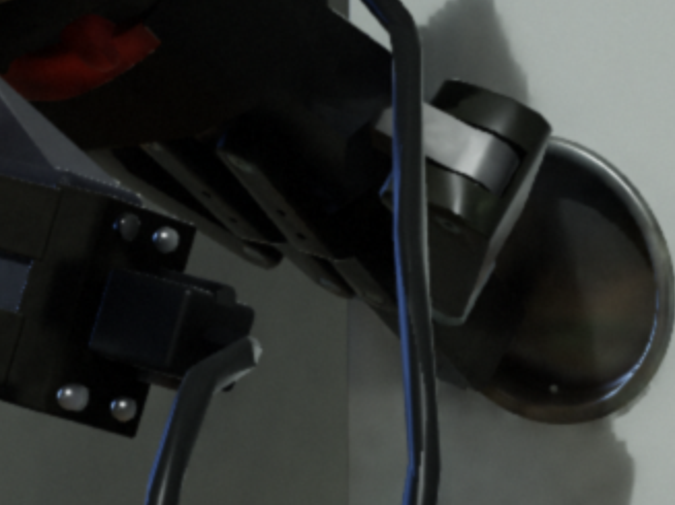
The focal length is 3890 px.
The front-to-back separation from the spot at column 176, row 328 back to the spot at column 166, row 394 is 75.2 centimetres.
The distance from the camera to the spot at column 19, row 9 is 68.2 centimetres.
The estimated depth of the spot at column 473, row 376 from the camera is 81.5 centimetres.
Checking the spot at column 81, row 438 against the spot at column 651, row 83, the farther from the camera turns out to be the spot at column 81, row 438.
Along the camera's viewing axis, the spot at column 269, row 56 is 71.1 centimetres out.
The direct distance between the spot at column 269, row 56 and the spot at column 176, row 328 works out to 10.8 centimetres.
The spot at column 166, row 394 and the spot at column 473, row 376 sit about 56.0 centimetres from each other.
